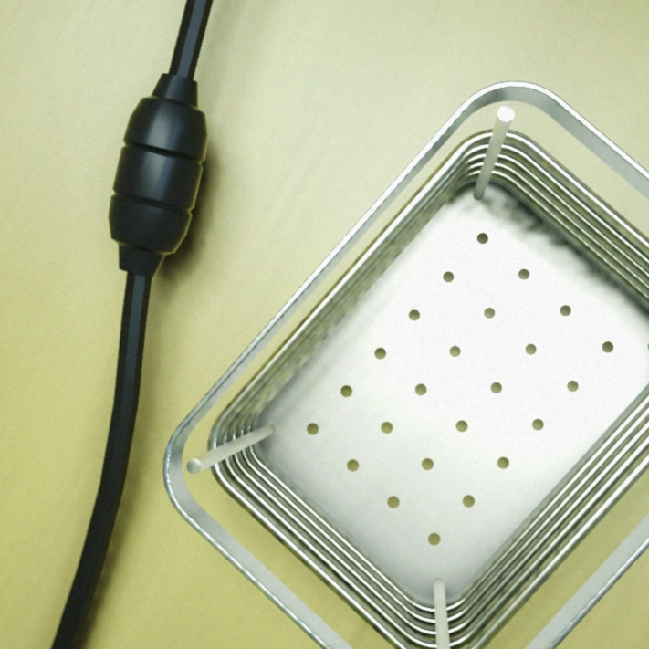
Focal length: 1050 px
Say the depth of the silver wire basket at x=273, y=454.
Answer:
273 millimeters.
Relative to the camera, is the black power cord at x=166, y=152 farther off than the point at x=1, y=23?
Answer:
Nope.
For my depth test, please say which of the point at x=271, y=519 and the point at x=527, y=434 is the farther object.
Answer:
The point at x=527, y=434.
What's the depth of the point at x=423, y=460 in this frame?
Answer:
279 millimeters.
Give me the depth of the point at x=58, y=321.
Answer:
289 millimeters.
